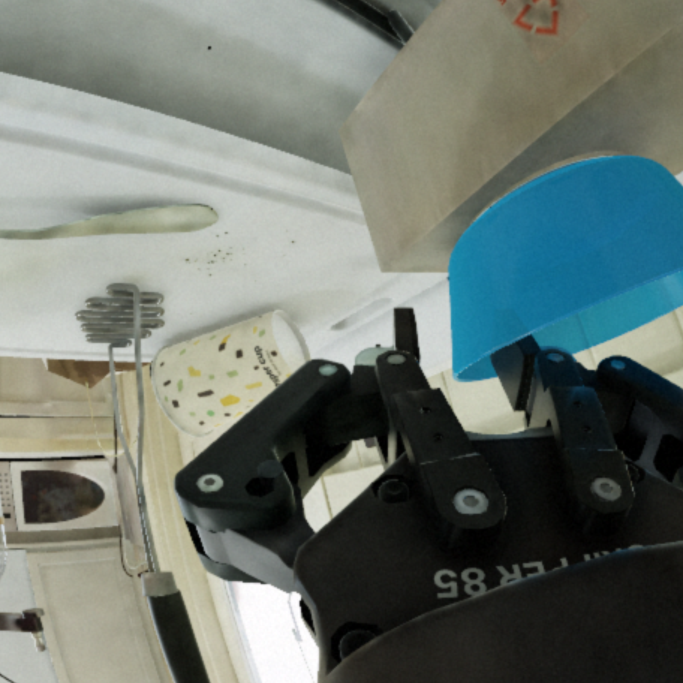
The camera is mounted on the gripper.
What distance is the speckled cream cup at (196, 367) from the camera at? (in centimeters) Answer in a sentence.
Its depth is about 34.0 centimeters.
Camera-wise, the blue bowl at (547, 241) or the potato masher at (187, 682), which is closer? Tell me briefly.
The blue bowl.
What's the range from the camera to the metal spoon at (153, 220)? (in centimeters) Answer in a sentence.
Its depth is about 20.0 centimeters.
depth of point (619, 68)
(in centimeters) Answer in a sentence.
The camera is 8.6 centimeters from point (619, 68).
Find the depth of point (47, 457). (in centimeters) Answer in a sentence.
The camera is 134.8 centimeters from point (47, 457).
